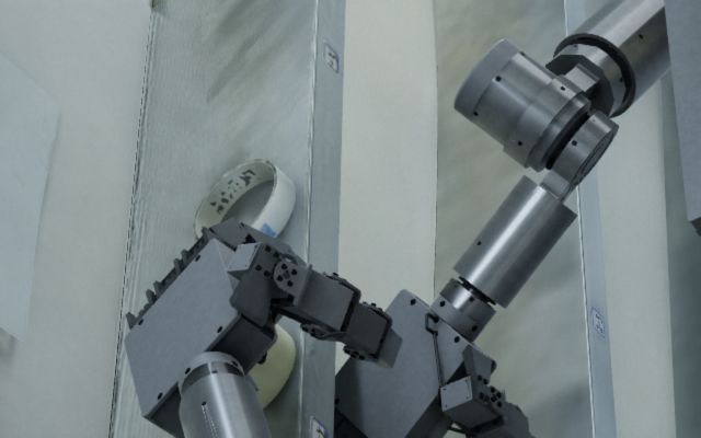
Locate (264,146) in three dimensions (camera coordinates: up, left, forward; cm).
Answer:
(5.8, 6.8, 209.3)

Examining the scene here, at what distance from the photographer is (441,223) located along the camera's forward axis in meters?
2.587

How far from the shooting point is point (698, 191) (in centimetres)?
147.0

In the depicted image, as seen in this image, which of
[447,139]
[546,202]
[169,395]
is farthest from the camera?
[447,139]

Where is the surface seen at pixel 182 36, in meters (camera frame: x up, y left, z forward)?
(0.158, 0.146, 2.283)

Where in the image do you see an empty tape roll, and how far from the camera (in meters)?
[279, 217], 2.001 meters

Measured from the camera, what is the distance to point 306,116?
6.830ft

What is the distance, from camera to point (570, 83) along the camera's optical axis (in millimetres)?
1939

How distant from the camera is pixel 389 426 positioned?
75.81 inches

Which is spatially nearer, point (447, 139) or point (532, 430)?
point (532, 430)

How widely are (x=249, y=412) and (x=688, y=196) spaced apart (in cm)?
30.0

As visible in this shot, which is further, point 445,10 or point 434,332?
point 445,10

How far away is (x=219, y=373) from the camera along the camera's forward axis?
1.609m

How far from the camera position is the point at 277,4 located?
2216 mm

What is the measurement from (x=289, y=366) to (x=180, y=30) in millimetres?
501

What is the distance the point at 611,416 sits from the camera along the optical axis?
2309mm

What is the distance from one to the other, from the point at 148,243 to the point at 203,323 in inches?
17.96

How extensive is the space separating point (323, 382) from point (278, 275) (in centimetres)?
26.4
